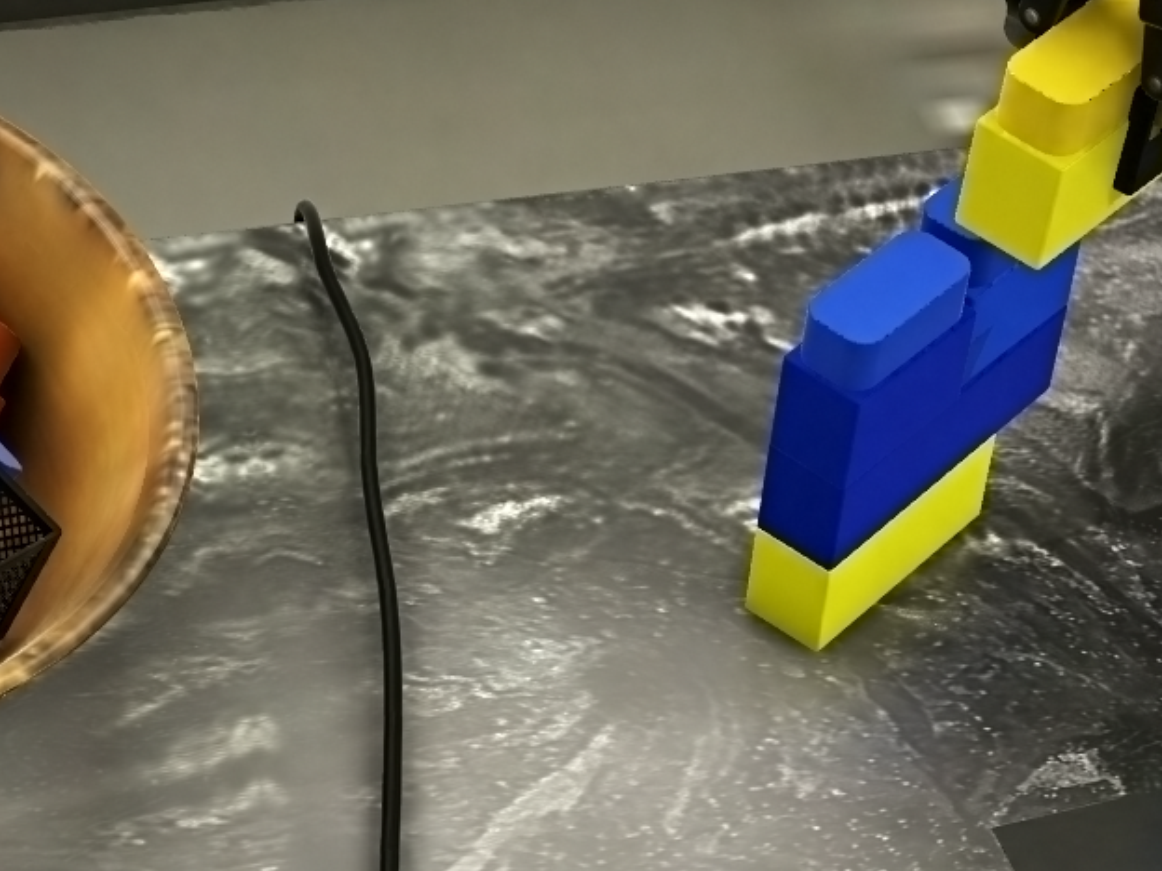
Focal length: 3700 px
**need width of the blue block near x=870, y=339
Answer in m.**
0.08 m

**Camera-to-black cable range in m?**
1.25 m

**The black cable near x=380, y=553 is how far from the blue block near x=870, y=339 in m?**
0.19 m

